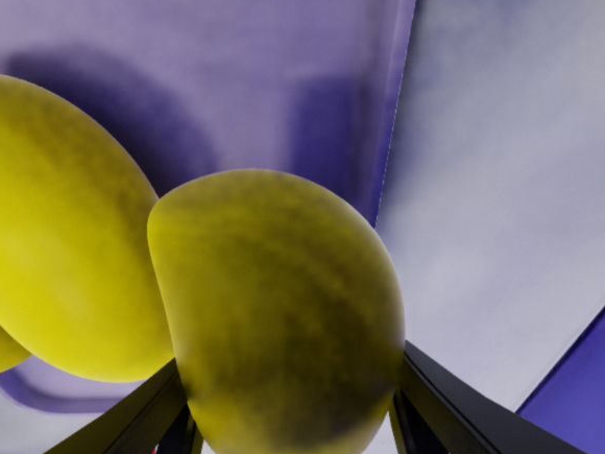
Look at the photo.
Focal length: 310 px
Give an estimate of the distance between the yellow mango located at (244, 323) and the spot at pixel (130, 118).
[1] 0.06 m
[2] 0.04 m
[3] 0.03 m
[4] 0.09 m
[4] 0.09 m
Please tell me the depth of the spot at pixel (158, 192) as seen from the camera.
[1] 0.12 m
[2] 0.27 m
[1] 0.12 m
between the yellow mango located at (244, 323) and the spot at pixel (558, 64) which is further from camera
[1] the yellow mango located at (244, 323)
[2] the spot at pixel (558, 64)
[2] the spot at pixel (558, 64)
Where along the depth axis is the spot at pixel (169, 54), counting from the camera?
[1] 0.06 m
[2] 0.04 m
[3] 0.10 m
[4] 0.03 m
[3] 0.10 m
